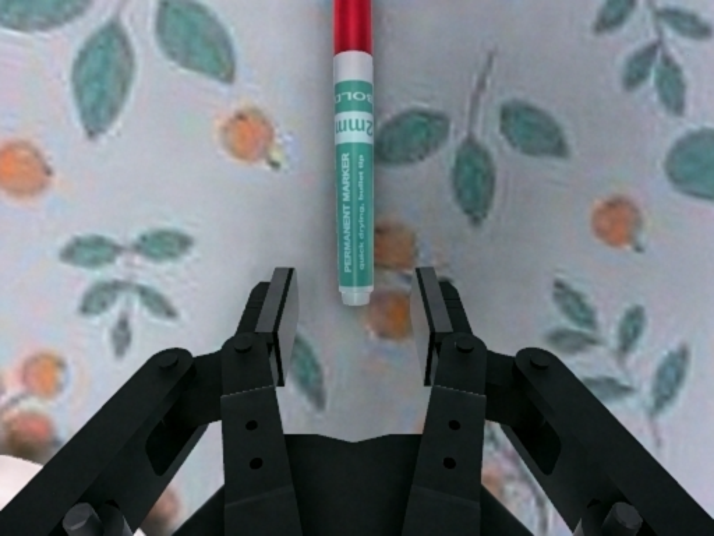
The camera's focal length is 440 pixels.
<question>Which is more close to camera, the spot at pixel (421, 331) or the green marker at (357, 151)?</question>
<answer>The spot at pixel (421, 331) is in front.</answer>
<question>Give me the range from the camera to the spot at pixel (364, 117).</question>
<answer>That's 7.0 inches.</answer>
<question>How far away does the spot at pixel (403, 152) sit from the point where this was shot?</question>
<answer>The depth is 7.6 inches.</answer>
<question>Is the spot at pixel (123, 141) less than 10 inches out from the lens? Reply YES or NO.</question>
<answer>YES</answer>
